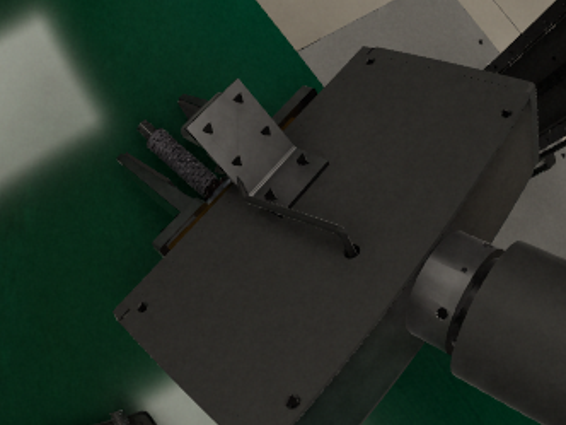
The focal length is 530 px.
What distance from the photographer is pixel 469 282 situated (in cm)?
14.7

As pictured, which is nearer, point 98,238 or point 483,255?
point 483,255

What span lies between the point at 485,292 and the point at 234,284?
8.0 cm

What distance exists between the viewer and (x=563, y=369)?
120 millimetres

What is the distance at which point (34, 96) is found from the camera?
0.964ft

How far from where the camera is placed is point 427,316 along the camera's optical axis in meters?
0.154

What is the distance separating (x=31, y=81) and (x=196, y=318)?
21.1 cm

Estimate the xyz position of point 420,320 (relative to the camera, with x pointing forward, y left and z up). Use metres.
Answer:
(0.156, -0.042, -0.033)

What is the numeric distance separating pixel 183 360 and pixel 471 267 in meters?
0.092

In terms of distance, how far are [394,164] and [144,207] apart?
0.535 ft

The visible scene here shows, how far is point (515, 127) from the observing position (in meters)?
0.174

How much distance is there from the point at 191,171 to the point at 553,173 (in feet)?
2.509

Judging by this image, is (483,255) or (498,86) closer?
(483,255)

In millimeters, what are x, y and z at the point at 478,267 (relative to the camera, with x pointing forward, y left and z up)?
(148, -57, -17)

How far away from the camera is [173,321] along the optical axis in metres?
0.173

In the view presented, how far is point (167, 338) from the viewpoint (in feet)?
0.557

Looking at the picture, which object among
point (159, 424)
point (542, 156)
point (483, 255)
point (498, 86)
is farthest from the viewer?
point (542, 156)

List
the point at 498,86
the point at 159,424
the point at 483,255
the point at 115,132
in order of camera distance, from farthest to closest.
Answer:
the point at 115,132
the point at 159,424
the point at 498,86
the point at 483,255

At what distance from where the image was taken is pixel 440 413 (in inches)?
11.72

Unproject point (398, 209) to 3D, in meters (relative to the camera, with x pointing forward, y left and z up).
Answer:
(0.168, -0.037, 0.001)

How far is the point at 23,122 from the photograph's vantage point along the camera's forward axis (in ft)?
0.950

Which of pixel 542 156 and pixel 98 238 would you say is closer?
pixel 98 238
